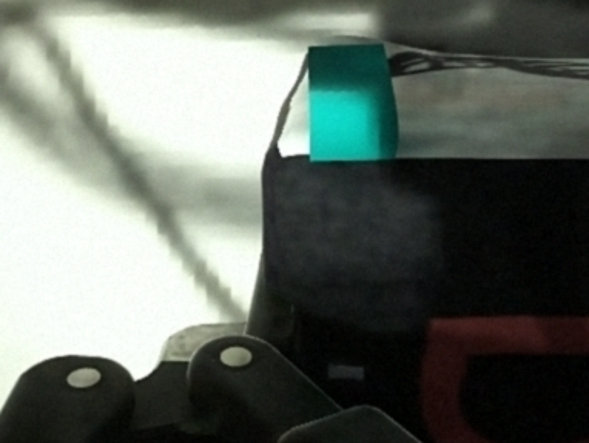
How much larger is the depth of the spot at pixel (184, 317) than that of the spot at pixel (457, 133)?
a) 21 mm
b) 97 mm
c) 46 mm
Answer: b) 97 mm
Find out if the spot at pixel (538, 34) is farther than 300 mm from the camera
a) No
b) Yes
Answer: a) No
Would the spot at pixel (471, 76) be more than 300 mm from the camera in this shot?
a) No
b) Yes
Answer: a) No
